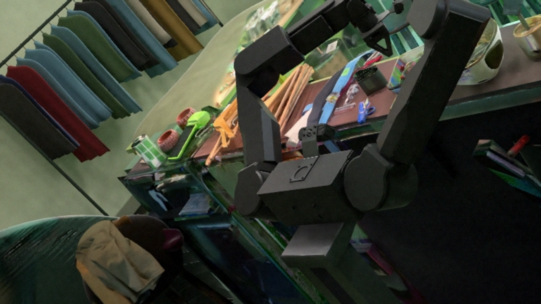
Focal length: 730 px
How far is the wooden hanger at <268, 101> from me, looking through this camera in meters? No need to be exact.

2.5 m

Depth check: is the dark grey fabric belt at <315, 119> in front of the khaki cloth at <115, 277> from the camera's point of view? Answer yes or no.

yes

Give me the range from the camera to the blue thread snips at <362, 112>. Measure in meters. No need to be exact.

2.1 m

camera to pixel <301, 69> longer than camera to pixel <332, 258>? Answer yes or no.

yes

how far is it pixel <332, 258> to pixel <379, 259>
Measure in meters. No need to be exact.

1.1 m

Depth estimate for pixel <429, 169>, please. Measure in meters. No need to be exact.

2.1 m

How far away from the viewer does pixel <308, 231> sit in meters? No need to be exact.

1.7 m

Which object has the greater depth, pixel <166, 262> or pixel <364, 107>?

pixel <166, 262>

